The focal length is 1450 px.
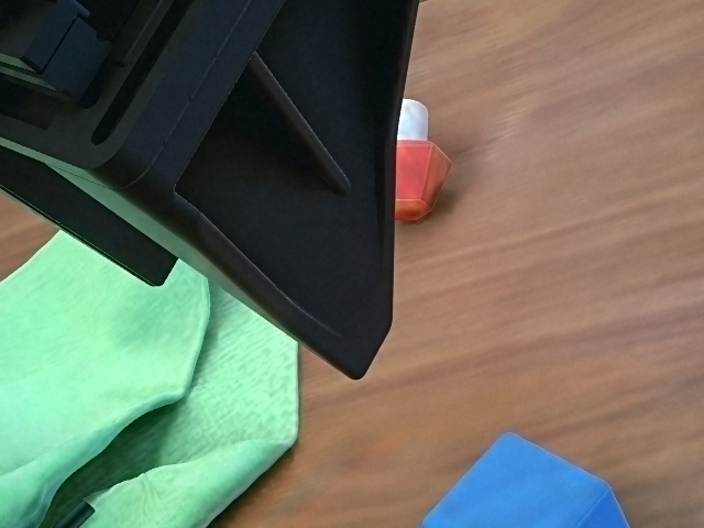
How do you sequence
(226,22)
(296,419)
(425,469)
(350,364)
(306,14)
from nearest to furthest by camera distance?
(226,22)
(306,14)
(350,364)
(425,469)
(296,419)

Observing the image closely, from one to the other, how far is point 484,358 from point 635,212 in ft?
0.191

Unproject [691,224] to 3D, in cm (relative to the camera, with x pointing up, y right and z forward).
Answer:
(1.0, 8.7, 37.1)

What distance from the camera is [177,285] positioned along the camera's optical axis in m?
0.418

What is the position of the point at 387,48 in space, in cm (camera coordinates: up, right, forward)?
(3.3, 0.5, 22.2)

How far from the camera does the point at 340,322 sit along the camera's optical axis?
23.9 centimetres

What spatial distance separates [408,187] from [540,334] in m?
0.066

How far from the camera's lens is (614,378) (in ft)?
1.126

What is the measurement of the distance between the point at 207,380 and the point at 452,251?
0.077 metres

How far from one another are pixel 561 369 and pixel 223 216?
0.159 m

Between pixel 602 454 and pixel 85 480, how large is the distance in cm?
14.5

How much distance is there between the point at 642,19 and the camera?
447mm

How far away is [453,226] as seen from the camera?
411 mm

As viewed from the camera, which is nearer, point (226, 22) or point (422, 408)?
point (226, 22)

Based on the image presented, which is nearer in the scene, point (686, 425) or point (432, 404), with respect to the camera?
point (686, 425)

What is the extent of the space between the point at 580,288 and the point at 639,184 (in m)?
0.039

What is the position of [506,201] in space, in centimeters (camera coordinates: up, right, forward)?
(1.8, 4.4, 40.9)

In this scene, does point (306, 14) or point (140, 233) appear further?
point (140, 233)

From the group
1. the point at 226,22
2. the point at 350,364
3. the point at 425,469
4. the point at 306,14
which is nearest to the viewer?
the point at 226,22

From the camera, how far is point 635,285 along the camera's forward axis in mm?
363

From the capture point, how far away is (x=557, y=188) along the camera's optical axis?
15.92 inches

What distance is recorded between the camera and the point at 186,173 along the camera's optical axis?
20.6 centimetres

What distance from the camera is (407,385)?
0.371 metres
